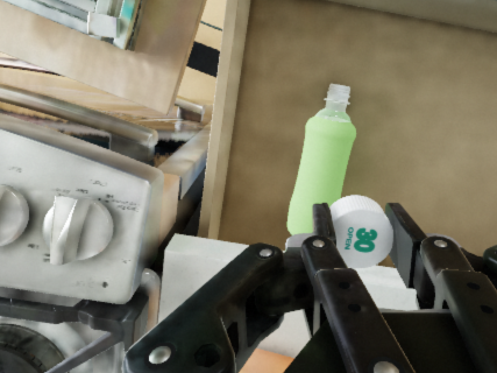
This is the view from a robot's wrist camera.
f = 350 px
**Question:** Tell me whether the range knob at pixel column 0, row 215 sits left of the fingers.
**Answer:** yes

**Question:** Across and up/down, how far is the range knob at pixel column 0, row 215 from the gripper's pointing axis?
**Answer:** left by 26.5 cm, down by 4.5 cm

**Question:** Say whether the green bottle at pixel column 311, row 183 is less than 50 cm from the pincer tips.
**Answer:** yes

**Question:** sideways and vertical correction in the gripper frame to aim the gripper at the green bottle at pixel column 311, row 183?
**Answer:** left by 0.2 cm, down by 7.1 cm

